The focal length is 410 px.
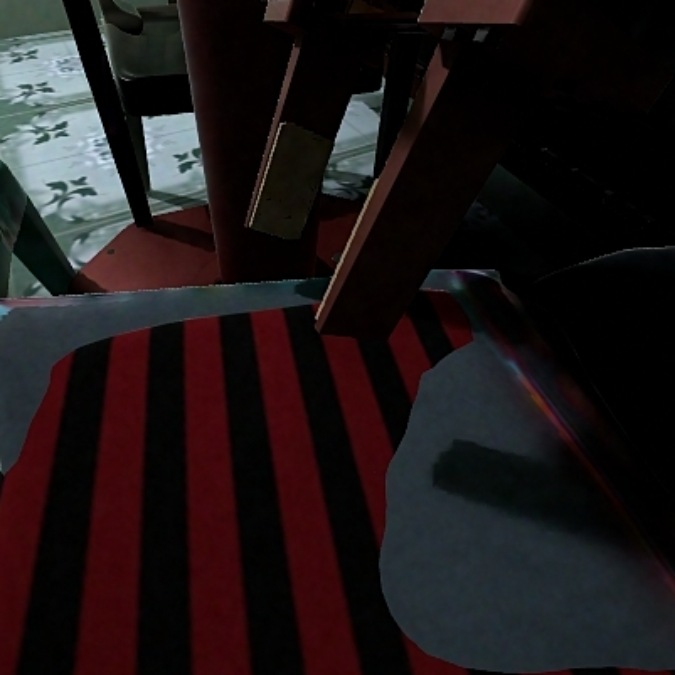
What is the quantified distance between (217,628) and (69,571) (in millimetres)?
39

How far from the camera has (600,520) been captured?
0.432 feet

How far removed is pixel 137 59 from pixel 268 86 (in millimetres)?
496

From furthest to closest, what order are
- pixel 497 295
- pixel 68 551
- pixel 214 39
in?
pixel 214 39 > pixel 497 295 > pixel 68 551

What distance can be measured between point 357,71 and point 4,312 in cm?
15.2

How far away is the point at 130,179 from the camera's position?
2.051 ft

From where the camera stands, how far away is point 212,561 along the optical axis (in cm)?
10.1

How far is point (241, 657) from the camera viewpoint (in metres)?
0.092

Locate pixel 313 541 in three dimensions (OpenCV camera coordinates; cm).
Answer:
(-0.7, 5.5, 11.0)

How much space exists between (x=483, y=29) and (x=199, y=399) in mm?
113

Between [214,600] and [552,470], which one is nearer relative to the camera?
[214,600]

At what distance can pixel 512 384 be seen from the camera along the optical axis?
0.158 m

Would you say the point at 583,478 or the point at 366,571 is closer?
the point at 366,571

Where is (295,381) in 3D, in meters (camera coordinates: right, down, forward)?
(-0.016, 0.015, 0.139)

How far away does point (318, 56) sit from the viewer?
0.137m

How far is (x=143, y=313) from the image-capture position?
0.150 m

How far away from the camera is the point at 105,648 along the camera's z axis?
8.6cm
